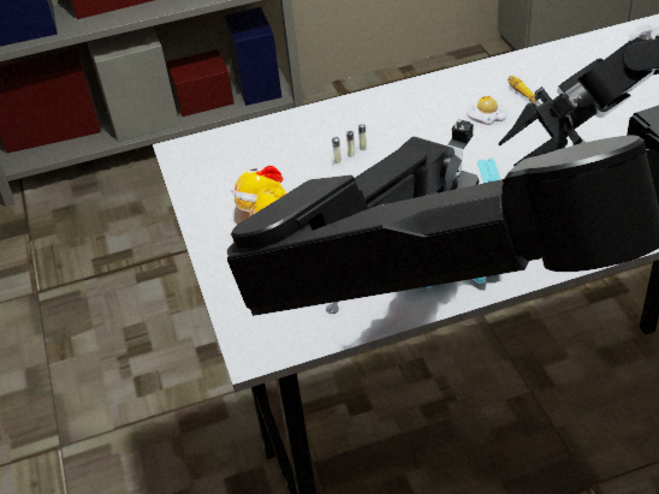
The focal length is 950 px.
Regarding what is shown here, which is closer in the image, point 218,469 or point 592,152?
point 592,152

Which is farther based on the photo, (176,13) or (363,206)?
(176,13)

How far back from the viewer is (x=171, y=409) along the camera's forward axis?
2.45 meters

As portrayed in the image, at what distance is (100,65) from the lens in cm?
292.6

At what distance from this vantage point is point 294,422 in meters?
1.54

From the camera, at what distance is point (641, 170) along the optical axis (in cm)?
88.5

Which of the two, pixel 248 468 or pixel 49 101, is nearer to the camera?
pixel 248 468

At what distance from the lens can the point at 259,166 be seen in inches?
65.43

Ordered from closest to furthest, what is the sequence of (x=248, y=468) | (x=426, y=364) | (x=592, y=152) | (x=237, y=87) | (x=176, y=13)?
(x=592, y=152), (x=248, y=468), (x=426, y=364), (x=176, y=13), (x=237, y=87)

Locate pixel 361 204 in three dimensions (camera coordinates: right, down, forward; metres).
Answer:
(0.038, -0.050, 1.140)

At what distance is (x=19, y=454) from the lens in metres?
2.38

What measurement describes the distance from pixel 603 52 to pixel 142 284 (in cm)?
151.8

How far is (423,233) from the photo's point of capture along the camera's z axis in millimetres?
966

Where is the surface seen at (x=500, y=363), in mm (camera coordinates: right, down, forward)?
(445, 303, 2469)

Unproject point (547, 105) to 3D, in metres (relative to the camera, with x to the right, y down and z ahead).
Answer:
(0.327, -0.213, 1.421)

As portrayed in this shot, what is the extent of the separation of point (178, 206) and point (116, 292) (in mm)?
1244

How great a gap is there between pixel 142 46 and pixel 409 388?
4.492 ft

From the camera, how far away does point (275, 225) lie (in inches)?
41.38

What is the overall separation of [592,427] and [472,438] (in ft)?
0.96

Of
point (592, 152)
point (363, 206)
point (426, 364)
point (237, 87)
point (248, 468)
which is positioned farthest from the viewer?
point (237, 87)

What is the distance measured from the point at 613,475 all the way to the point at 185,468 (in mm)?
1015

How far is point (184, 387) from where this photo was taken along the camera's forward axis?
8.184 ft

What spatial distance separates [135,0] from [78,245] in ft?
2.53
